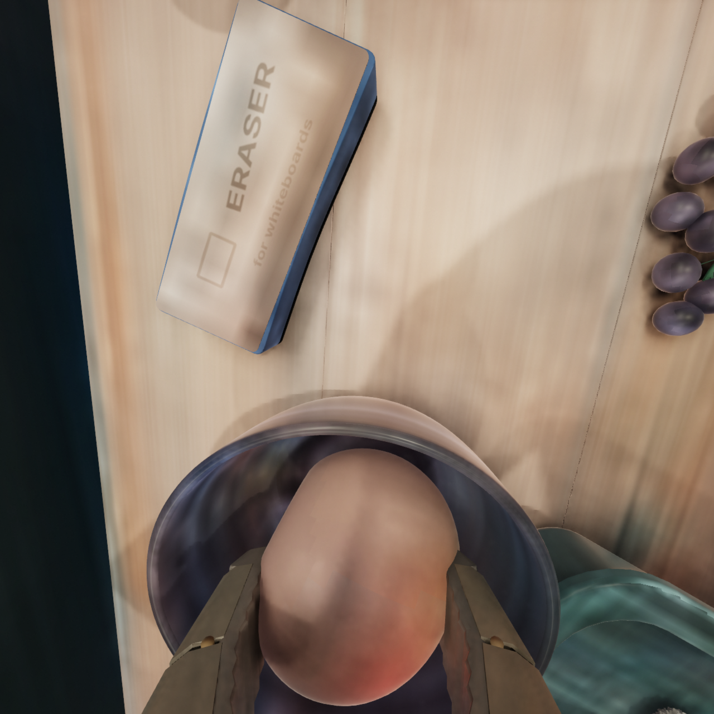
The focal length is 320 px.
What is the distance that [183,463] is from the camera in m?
0.206

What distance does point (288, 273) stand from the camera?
0.143 meters

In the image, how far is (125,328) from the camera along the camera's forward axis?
7.45 inches

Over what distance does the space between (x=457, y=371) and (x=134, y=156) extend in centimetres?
20.4

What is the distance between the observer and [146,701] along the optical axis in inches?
10.16

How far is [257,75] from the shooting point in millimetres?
127

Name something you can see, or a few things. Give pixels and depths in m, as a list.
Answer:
- dark purple grapes [699,300]: 0.142 m
- orange peach [366,514]: 0.104 m

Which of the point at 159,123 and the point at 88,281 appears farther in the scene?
the point at 88,281

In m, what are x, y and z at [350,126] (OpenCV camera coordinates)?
(-0.003, -0.092, 0.129)

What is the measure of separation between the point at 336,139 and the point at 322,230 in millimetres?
43

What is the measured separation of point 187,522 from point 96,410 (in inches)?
5.06

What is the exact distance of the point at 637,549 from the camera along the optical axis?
190mm

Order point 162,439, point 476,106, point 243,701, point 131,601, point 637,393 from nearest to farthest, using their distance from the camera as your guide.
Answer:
point 243,701, point 476,106, point 637,393, point 162,439, point 131,601

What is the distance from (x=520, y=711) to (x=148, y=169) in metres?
0.244

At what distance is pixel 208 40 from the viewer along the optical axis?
6.03 inches

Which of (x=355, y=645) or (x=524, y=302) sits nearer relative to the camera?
(x=355, y=645)

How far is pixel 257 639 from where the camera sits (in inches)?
4.03

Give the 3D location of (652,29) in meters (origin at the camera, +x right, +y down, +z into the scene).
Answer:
(0.125, -0.138, 0.137)
